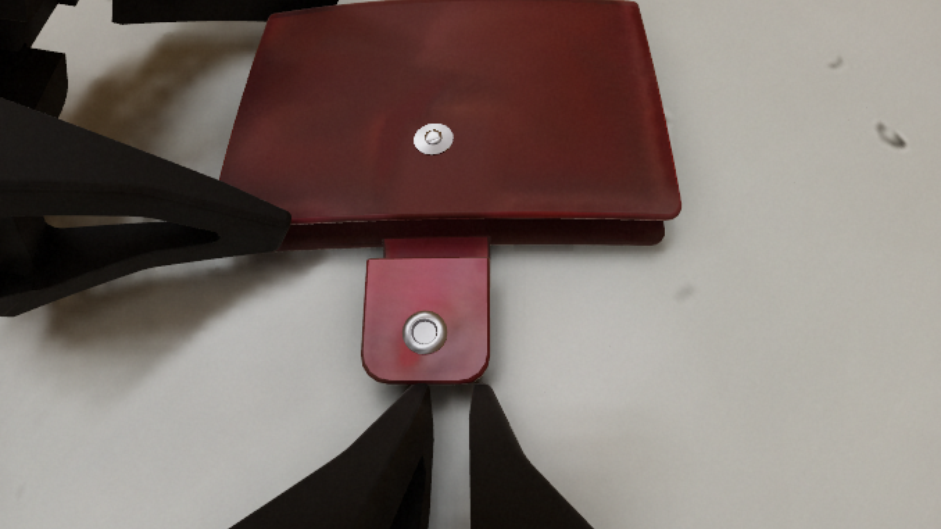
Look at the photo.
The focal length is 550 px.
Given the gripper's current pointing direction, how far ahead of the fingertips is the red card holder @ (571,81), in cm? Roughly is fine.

6 cm.

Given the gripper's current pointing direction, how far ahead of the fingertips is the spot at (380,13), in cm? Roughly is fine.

8 cm.

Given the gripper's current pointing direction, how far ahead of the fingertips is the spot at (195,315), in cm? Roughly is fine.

2 cm.

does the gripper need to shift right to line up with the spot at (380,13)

No.

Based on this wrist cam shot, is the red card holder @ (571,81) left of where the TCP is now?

No.

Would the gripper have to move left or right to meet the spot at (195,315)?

Left.

